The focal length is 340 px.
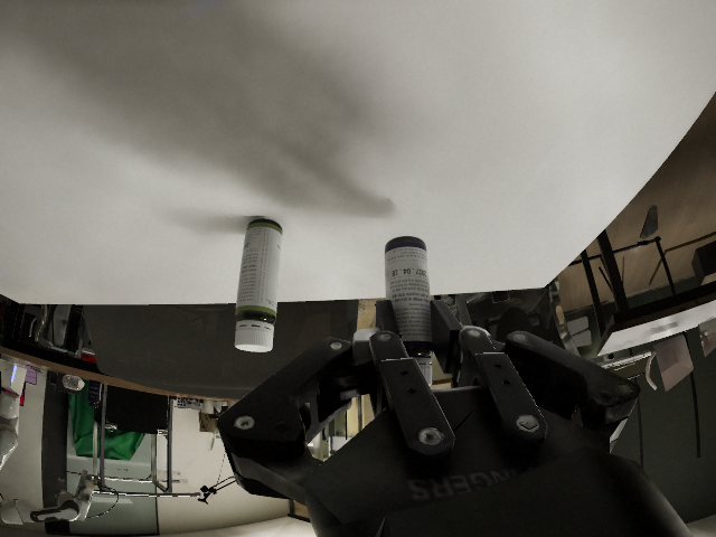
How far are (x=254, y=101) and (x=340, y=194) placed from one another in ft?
0.244

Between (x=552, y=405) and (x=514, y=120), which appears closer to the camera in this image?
(x=552, y=405)

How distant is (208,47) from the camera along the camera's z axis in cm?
9.5

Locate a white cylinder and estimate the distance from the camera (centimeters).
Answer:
[254, 273], 18.3 centimeters

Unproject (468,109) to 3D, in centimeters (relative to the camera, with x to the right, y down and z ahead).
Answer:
(4.7, -6.8, 12.7)

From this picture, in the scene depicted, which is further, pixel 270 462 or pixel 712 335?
pixel 712 335

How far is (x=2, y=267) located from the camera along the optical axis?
0.819 ft

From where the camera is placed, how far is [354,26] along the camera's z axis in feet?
0.306

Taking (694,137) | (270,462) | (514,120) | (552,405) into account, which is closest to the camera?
(270,462)

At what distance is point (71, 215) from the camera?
0.179 meters

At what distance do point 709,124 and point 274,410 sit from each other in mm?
1818

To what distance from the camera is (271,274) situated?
188 mm

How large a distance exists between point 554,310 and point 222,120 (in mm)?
1128

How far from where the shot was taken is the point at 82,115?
0.358 feet

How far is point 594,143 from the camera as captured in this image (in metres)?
0.137

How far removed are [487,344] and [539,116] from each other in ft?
0.337

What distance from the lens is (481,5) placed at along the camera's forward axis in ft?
0.271

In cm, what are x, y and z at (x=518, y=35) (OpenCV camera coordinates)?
(5.8, -8.4, 9.1)
